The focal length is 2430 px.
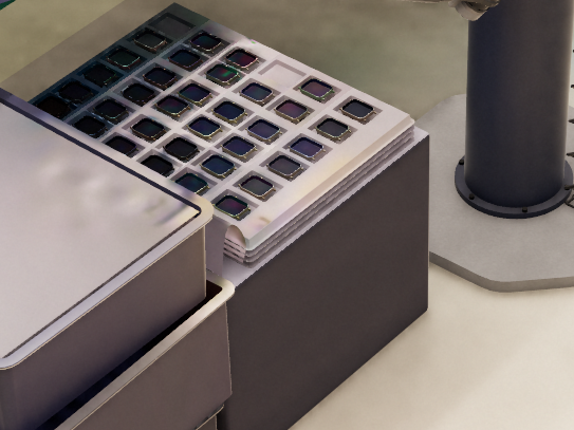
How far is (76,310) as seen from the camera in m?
3.322

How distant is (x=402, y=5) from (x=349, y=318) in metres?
1.089

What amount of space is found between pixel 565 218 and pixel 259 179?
0.765 metres

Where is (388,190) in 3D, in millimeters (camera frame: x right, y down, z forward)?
(162, -39, 3897)

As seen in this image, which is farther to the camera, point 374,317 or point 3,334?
point 374,317

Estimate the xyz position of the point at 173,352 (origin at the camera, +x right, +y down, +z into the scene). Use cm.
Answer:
(-16.5, 20.0, 354.3)

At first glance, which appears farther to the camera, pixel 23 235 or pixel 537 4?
pixel 537 4

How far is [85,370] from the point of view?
341.0 cm

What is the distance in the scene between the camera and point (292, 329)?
383.8 cm

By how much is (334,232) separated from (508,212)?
1.931ft

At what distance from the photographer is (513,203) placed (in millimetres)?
4317

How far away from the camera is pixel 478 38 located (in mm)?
4137

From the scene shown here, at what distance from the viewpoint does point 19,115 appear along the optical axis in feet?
12.029

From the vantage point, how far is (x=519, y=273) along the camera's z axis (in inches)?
165.60

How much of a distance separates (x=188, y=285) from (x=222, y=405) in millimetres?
268

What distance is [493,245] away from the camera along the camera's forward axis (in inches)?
167.86

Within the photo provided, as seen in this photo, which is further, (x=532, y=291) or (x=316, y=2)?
(x=316, y=2)
